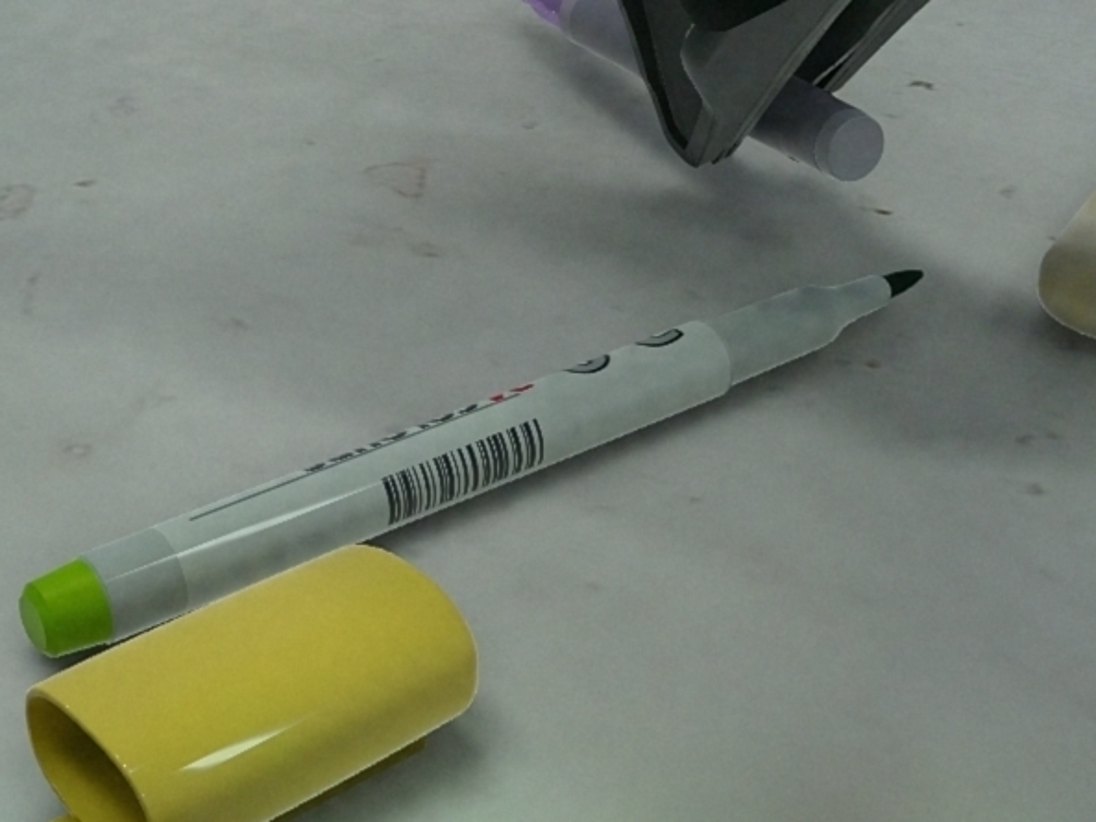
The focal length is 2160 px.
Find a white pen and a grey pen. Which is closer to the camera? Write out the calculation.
White pen: at (438, 470), depth ≈ 25.3 cm
Grey pen: at (830, 150), depth ≈ 30.3 cm
Compare the depths: 25.3 < 30.3
Answer: white pen
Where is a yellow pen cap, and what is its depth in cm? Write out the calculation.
Position in the image: (370, 651)
Edge pixels: (60, 801), (461, 614)
Size in the image = sqrt((461 - 60)^2 + (801 - 614)^2) = 442 px
Real size ≈ 4.3 cm
Depth = focal length * real size / size in the image = 2160 * 4.3 / 442 = 21.0 cm
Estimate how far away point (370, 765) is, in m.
0.219
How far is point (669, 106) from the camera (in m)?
0.325
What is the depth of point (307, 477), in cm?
24.7
